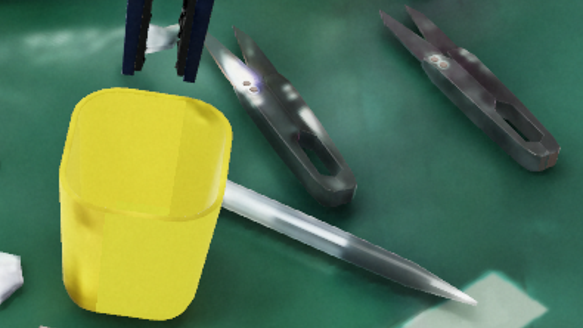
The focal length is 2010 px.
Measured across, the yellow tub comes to 5.1 centimeters.
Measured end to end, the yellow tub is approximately 7.6 centimeters.
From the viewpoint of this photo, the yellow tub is 70.2 centimeters away.
